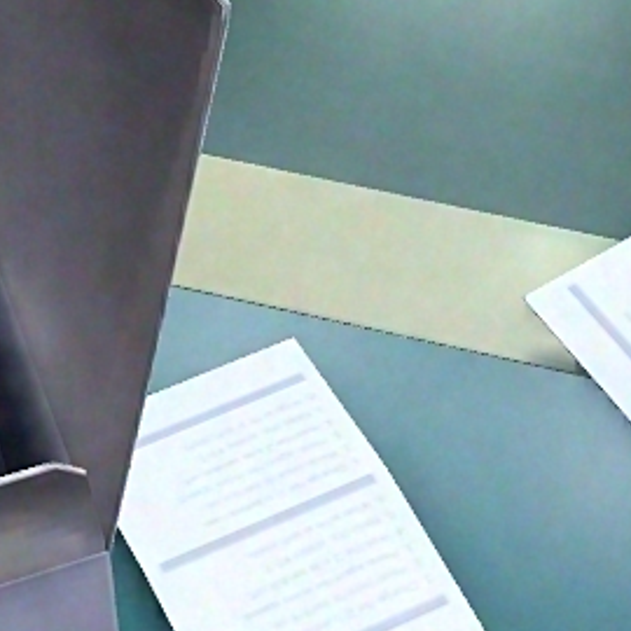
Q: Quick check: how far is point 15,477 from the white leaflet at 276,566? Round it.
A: 9 inches
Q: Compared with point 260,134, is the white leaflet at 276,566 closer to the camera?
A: Yes
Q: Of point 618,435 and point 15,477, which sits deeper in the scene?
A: Point 618,435
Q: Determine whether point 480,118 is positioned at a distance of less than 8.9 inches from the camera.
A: No
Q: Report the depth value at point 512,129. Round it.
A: 18 inches
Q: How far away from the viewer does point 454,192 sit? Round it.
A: 17 inches
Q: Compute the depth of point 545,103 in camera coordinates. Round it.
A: 18 inches
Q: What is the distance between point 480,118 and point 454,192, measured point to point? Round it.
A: 1 inch
